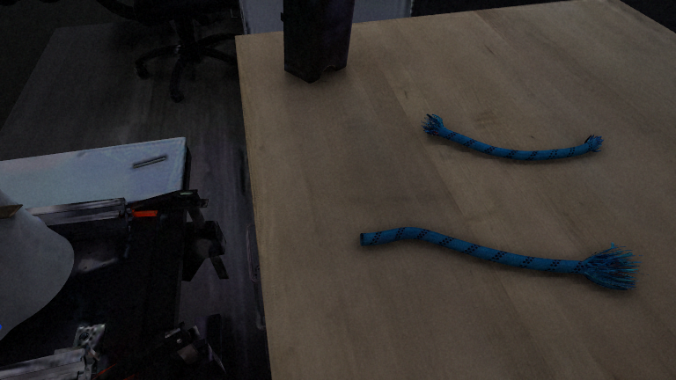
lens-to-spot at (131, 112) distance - 2.04 metres
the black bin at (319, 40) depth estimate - 0.61 metres
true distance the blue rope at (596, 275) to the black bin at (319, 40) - 0.46 metres
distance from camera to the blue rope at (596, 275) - 0.40 metres
